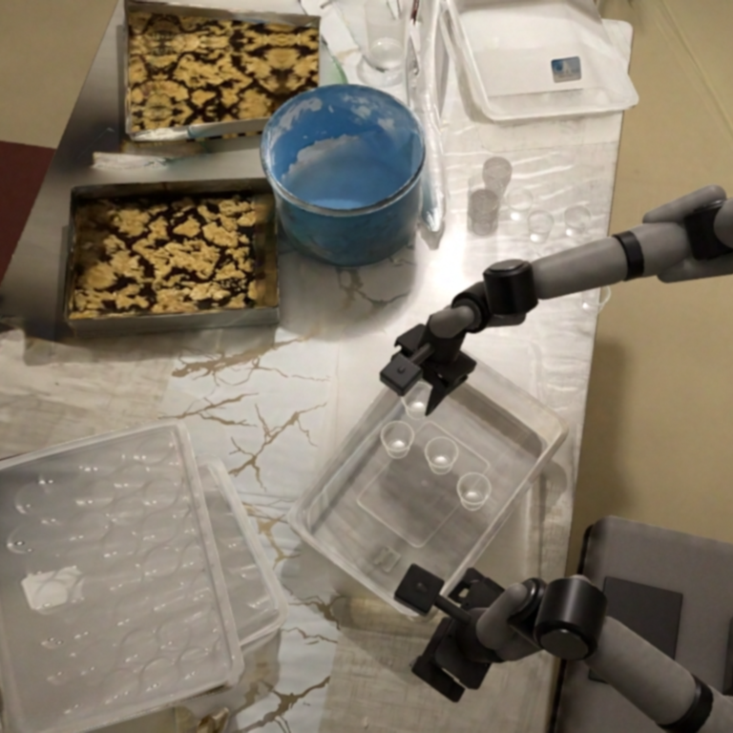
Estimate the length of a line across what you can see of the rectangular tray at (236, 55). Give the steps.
Real span: about 33.8 cm
Opposite edges: (124, 73), (319, 73)
Apparent span = 319 - 124 = 195 px
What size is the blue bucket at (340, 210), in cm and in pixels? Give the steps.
Real span: about 28.7 cm
Opposite edges: (320, 86), (382, 259)
Apparent span = sqrt((382 - 320)^2 + (259 - 86)^2) = 184 px
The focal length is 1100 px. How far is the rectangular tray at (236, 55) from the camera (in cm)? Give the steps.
Distance = focal length * real span / apparent span = 1100 * 33.8 / 195 = 190.7 cm
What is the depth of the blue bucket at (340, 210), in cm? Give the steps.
Distance = focal length * real span / apparent span = 1100 * 28.7 / 184 = 171.6 cm
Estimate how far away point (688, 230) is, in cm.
140.6
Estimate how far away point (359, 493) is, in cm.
155.9
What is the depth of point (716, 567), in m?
2.100
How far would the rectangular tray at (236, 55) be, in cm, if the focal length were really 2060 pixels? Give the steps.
Distance = focal length * real span / apparent span = 2060 * 33.8 / 195 = 357.1 cm
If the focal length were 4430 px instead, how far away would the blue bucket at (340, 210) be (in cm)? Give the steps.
Distance = focal length * real span / apparent span = 4430 * 28.7 / 184 = 691.0 cm
